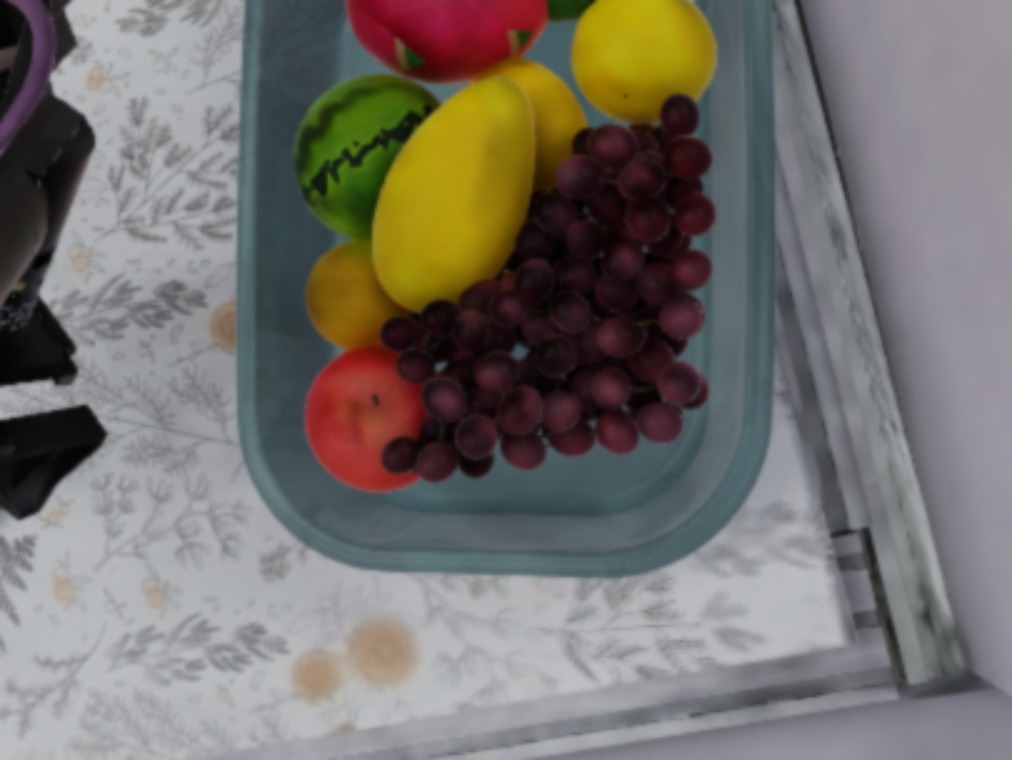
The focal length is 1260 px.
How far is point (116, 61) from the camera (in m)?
0.755
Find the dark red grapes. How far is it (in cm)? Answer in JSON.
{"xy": [575, 323], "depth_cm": 58.0}
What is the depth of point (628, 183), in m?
0.561
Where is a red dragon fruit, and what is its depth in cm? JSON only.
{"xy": [408, 11], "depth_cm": 61.9}
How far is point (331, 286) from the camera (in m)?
0.643
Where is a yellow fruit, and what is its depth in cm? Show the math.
Pixel: (443, 213)
Endpoints: (412, 310), (501, 78)
Size in pixels = sqrt((501 - 412)^2 + (310 - 78)^2) = 248 px
Real size ≈ 11.8 cm
Distance from the camera = focal length * real size / size in pixels = 1260 * 11.8 / 248 = 60.0 cm
